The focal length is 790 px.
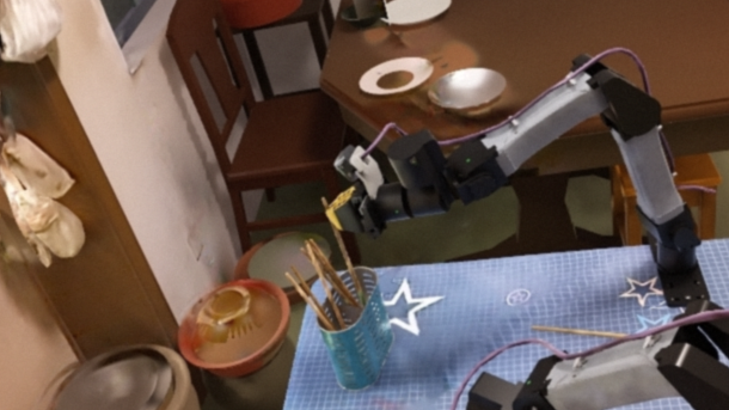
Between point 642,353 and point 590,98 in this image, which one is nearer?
point 642,353

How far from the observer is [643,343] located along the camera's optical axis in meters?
0.80

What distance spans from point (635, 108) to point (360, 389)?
63.4 cm

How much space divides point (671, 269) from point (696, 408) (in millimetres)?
695

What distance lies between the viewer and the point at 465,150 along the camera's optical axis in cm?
118.6

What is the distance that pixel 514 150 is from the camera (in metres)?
1.16

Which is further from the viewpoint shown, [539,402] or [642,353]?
[539,402]

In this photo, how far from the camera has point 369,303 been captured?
1.32 m

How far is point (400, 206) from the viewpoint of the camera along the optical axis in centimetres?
118.4

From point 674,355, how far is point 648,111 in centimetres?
52.6

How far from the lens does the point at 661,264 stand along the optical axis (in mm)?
1405

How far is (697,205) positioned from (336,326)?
3.988ft

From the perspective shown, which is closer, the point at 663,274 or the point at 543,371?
the point at 543,371

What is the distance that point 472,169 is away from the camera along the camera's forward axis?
3.766 feet

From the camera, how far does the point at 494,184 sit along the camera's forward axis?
1153 millimetres

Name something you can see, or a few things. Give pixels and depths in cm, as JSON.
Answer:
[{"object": "shiny silver plate", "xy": [463, 85], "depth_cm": 207.2}]

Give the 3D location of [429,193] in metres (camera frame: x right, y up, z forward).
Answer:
(0.095, 0.018, 1.161)

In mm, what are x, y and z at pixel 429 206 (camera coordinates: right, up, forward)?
(96, -2, 1167)
